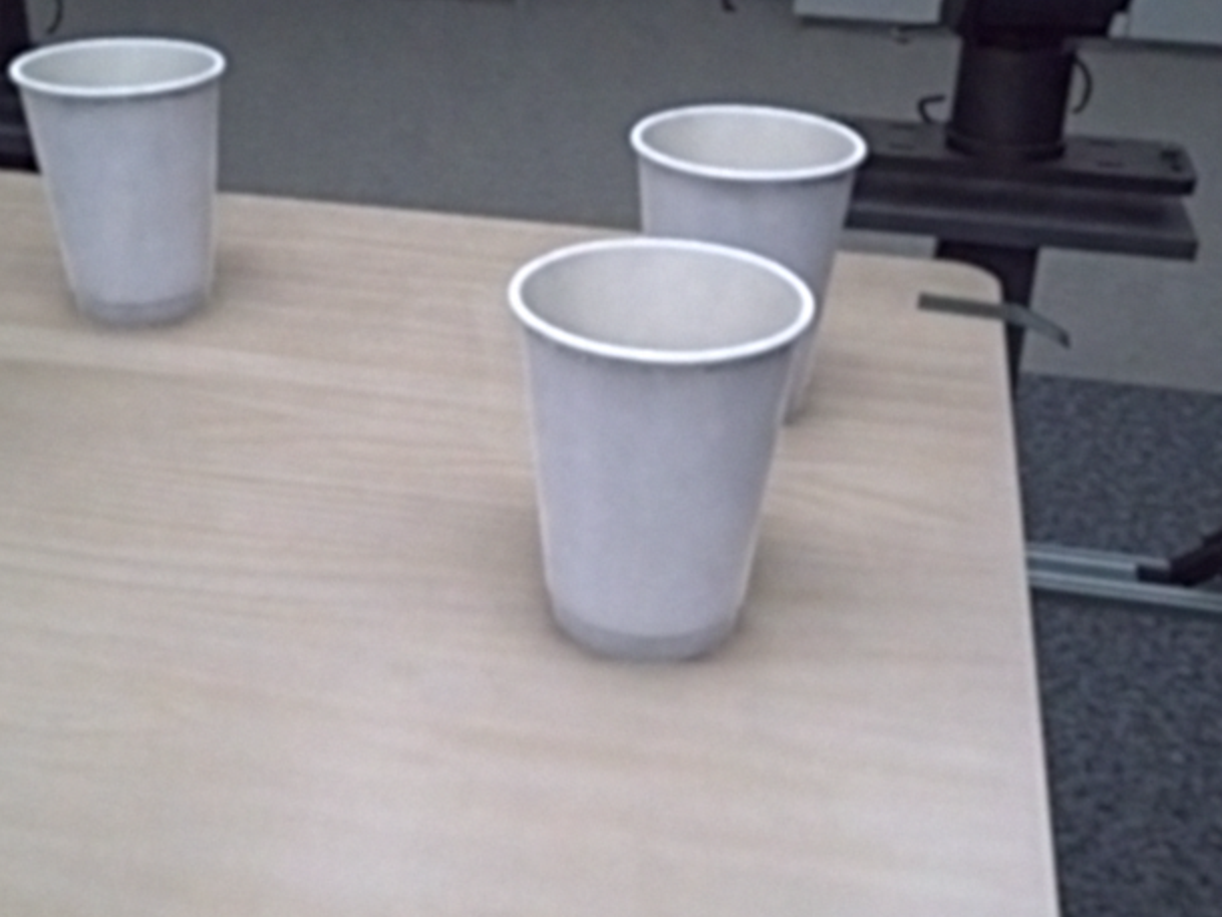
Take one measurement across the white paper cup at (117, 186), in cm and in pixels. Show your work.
Physical size ≈ 13.1 cm
Edges: (117, 40), (117, 325)
Apparent size = 325 − 40 = 285 px
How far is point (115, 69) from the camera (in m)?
0.707
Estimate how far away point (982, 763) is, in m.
0.437
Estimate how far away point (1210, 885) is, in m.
1.403
